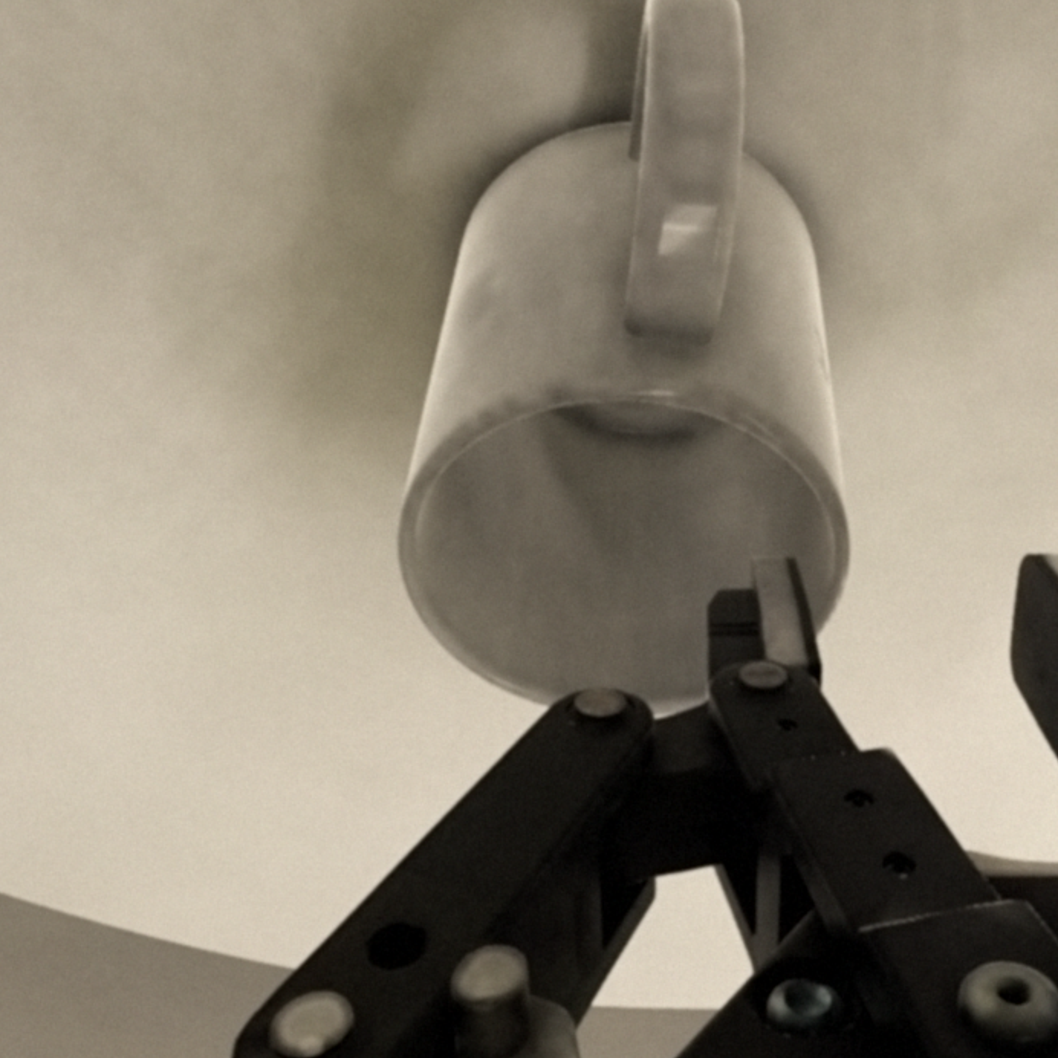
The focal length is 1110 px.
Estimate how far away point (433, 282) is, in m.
0.259
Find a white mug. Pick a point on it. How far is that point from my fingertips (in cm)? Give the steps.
Where the fingertips would meet: pixel (901, 610), depth ≈ 17.2 cm
White mug: pixel (532, 511), depth ≈ 25.0 cm
Ahead = object depth − fingertip depth = 25.0 − 17.2 = 7.8 cm
Right of the fingertips ≈ -6.8 cm
Down from the fingertips ≈ -2.0 cm
Total distance = √(ahead² + right² + down²) = √(7.8² + (-6.8)² + (-2.0)²) = 10.5 cm
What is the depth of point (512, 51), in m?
0.223
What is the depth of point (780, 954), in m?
0.089
